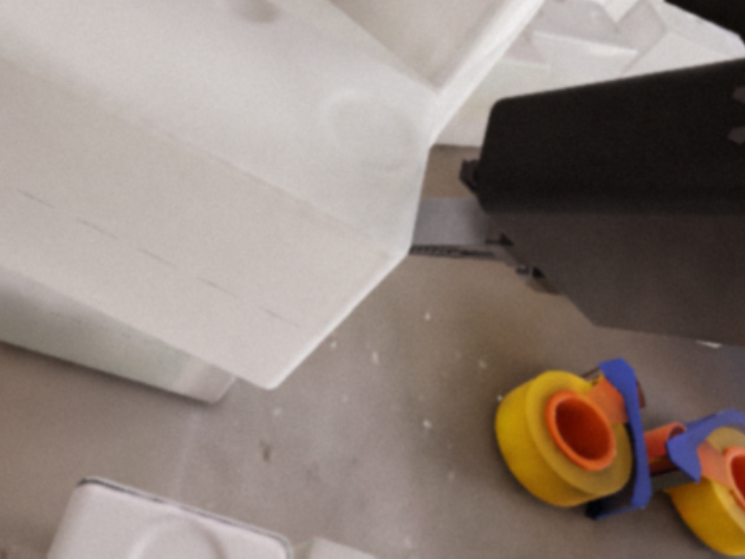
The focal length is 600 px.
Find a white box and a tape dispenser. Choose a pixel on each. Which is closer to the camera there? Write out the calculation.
White box: at (116, 286), depth ~ 30.8 cm
Tape dispenser: at (574, 405), depth ~ 58.5 cm
Comparison: 30.8 < 58.5
Answer: white box
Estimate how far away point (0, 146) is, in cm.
25.4
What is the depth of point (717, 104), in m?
0.15
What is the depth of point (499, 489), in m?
0.56
